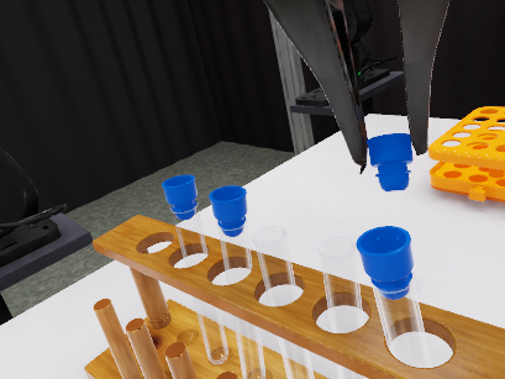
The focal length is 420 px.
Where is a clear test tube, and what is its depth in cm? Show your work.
Location: (277, 257)
Opposite edges: (260, 268), (291, 263)
Span in the image = √((291 - 260)² + (268 - 263)²) = 31 px
Real span ≈ 1.3 cm
Depth = focal length · real span / span in the image = 420 · 1.3 / 31 = 17.6 cm
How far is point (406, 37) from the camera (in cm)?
12.7
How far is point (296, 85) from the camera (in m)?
1.543
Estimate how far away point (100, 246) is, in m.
0.245
